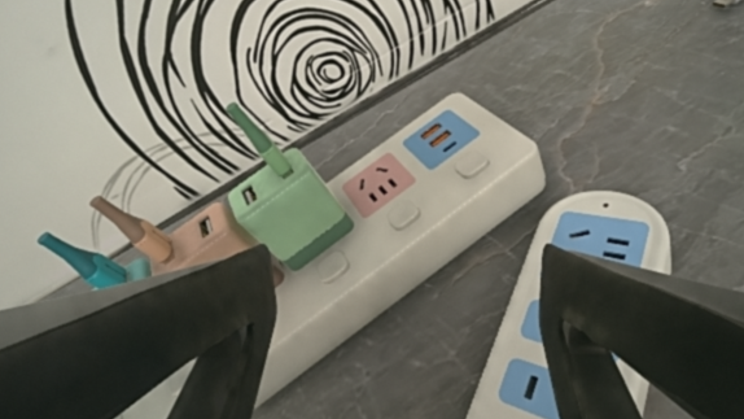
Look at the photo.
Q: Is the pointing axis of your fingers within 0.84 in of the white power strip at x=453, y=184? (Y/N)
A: N
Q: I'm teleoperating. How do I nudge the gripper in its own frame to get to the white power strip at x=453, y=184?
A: Right: 0.9 in, down: 1.3 in, forward: 5.6 in
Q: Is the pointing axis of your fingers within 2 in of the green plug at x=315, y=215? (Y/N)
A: N
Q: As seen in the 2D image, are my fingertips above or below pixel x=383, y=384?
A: Above
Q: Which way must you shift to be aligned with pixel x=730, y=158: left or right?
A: Right
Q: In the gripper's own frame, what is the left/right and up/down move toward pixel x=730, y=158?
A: Right: 5.9 in, down: 0.7 in
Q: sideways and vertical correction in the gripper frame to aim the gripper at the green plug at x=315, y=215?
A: Left: 1.7 in, down: 1.7 in
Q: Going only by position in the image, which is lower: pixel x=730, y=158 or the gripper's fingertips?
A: The gripper's fingertips
